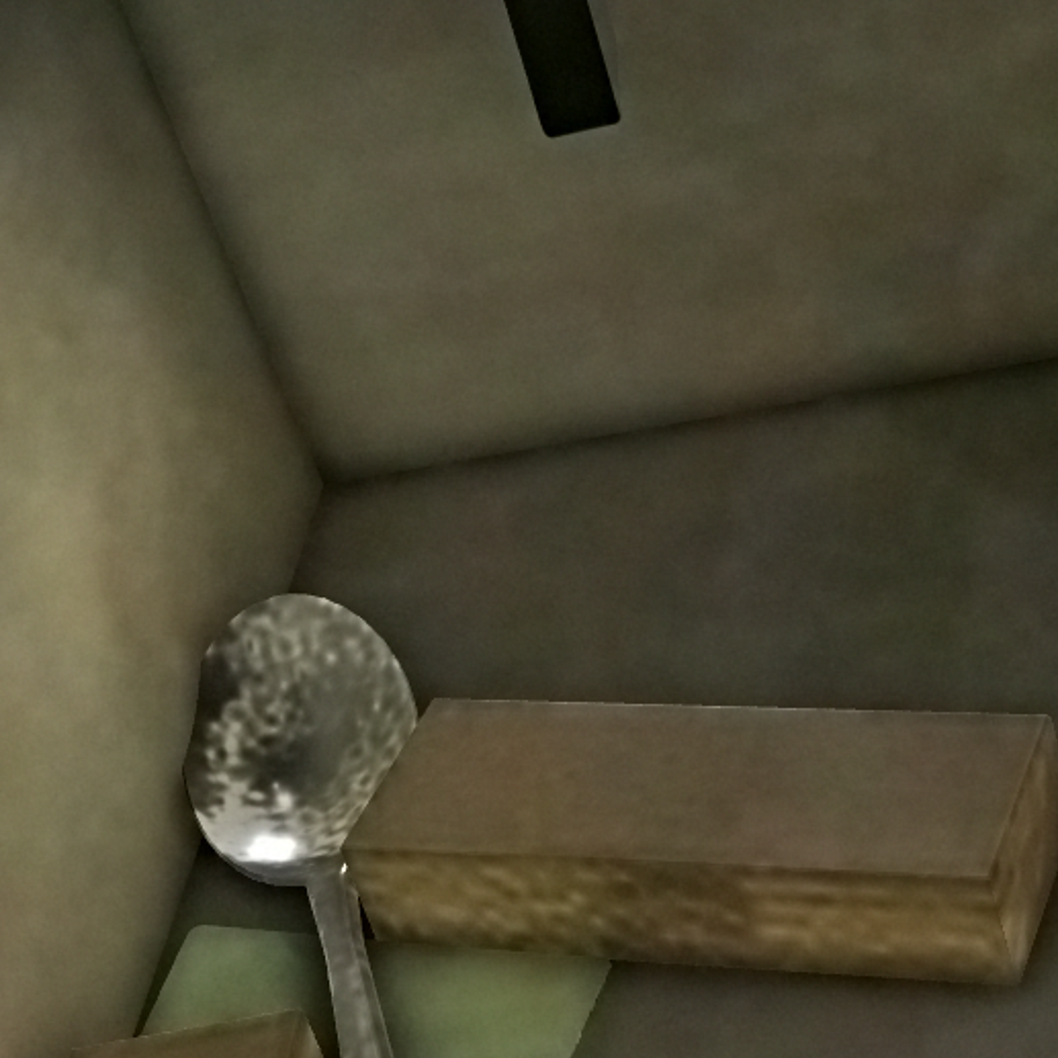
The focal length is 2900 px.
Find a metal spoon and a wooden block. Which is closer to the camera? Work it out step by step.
Metal spoon: pixel (271, 684), depth: about 35.9 cm
Wooden block: pixel (606, 805), depth: about 31.2 cm
Comparison: 31.2 < 35.9
Closer: wooden block
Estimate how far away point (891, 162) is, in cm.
38.4
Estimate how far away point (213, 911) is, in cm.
33.5
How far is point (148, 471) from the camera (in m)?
0.357
